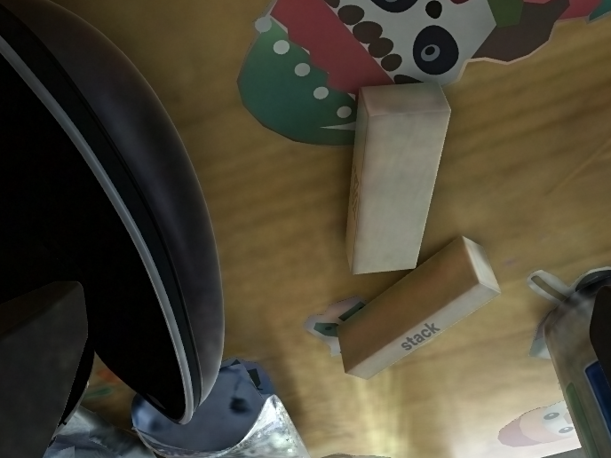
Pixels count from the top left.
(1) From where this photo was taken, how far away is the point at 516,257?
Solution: 271 millimetres
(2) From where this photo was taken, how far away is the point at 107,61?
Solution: 142 millimetres
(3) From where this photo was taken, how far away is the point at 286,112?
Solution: 198 millimetres
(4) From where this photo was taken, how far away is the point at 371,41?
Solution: 182 millimetres
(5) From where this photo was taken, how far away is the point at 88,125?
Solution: 135 millimetres
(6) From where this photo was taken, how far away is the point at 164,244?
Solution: 150 millimetres
